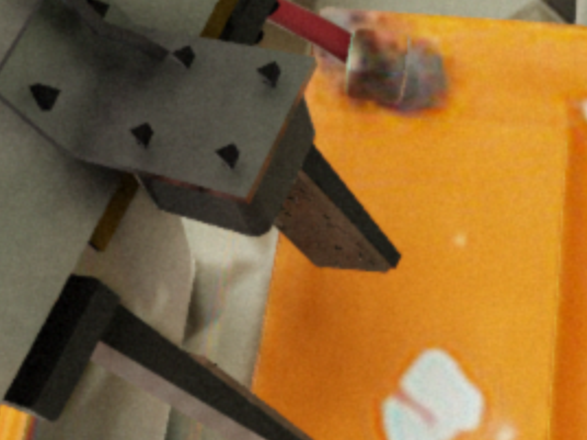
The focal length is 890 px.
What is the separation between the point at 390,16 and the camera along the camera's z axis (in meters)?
0.410

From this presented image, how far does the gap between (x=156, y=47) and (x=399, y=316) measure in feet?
0.698

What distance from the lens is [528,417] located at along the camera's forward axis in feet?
1.076

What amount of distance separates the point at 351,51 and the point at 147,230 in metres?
0.241

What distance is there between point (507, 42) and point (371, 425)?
17.7 cm

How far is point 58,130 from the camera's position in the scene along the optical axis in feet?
0.483

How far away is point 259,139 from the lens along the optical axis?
14.1 cm

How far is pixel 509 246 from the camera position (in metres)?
0.357

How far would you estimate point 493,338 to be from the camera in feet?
1.118

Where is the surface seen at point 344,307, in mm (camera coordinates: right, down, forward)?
(19, 34, 347)

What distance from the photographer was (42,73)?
0.145 m

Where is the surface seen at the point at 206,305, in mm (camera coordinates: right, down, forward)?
(-74, 73, 764)

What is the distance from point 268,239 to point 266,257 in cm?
1.7

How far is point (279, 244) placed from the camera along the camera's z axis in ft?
1.184

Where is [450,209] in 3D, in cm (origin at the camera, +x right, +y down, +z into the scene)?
(6.0, -0.4, 36.4)

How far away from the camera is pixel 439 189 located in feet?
1.206
